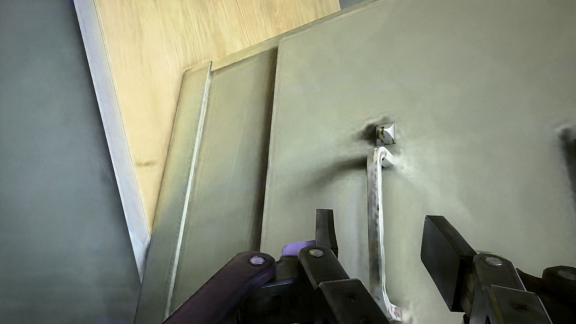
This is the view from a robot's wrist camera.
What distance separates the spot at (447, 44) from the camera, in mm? The camera is 238 mm from the spot at (447, 44).
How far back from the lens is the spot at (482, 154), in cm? Around 20.2 cm.
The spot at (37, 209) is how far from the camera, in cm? Looks like 46.7 cm.
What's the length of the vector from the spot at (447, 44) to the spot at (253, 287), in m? It's about 0.203 m.
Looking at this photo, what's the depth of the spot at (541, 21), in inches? Approximately 8.3 in.
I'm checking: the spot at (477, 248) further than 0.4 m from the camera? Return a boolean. false
